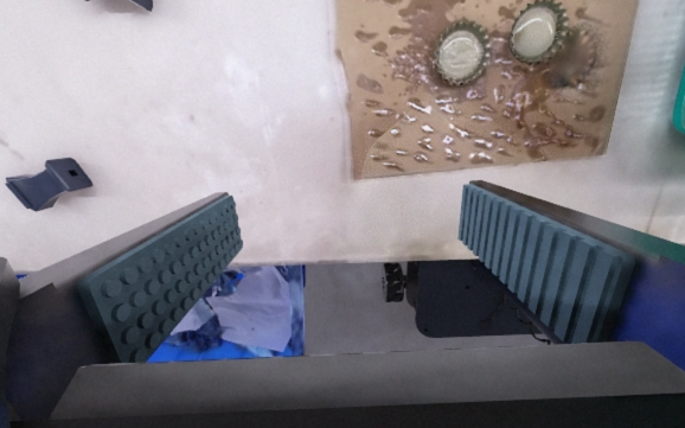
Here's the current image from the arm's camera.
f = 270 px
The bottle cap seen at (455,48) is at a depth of 15.1 centimeters.
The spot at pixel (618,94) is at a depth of 16.1 centimeters.
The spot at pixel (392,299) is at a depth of 92.7 centimeters.
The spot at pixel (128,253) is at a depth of 5.4 centimeters.
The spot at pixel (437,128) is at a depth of 16.8 centimeters.
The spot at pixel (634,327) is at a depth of 4.2 centimeters.
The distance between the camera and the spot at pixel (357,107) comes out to 16.5 centimeters.
